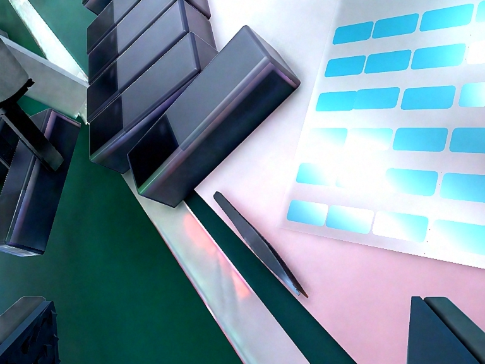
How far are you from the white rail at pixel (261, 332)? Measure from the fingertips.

8.3 in

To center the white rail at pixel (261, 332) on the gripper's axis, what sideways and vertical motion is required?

right 0.6 in, down 4.1 in

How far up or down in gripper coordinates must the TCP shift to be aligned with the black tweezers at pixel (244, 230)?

down 1.7 in

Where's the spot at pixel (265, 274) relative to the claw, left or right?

right

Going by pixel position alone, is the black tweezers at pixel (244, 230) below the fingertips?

no

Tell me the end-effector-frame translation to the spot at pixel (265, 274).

right 0.7 in, down 2.8 in, forward 8.0 in

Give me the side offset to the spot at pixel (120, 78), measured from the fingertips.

left 5.0 in

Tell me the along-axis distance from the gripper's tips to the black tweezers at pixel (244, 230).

8.7 in

